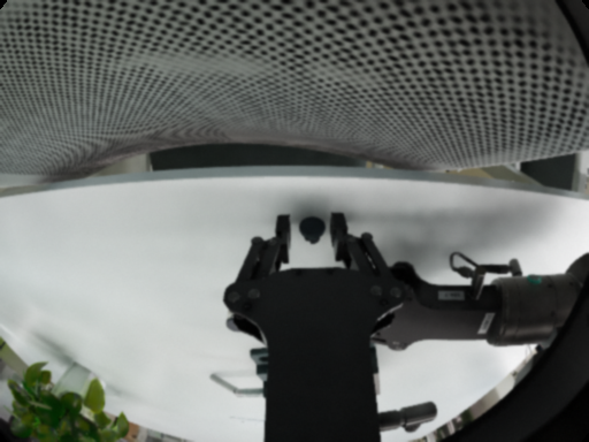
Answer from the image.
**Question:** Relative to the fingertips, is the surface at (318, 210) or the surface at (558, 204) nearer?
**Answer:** the surface at (318, 210)

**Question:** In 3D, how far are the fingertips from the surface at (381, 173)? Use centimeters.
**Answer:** roughly 6.6 cm

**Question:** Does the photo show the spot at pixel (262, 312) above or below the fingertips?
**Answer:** below

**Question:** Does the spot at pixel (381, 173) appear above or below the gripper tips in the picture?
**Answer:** above

